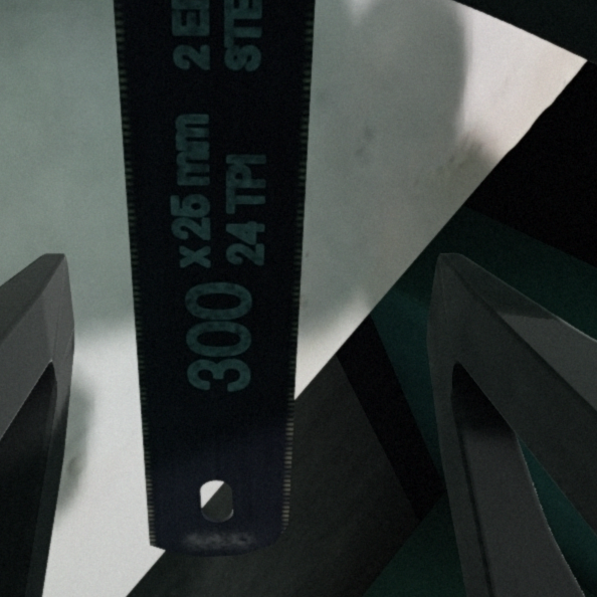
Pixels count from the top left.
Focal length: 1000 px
Straight-line distance, the surface at 360,162 to the surface at 168,243? (Unit: millimeters) Use a full sentence. -> Going straight from the surface at 360,162 to the surface at 168,243 covers 209 mm.
What is the depth value of the surface at 417,114? (Unit: millimeters) Use a full sentence. -> The depth of the surface at 417,114 is 346 mm.
What's the depth of the surface at 249,91 in this frame? (Unit: millimeters) Use a full sentence. -> The distance between the lens and the surface at 249,91 is 118 mm.
please estimate depth for the surface at 304,9
(Unit: millimeters) Use a full sentence. -> The distance between the lens and the surface at 304,9 is 112 mm.
Find the distance between the surface at 304,9 and the surface at 505,594. (Unit: millimeters) Use a full sentence. -> Measured point to point, the surface at 304,9 and the surface at 505,594 are 68 mm apart.
Checking: how far is the surface at 168,243 from my camera right now? (Unit: millimeters) Use a full sentence. -> Seen from the camera, the surface at 168,243 lies at a depth of 131 mm.
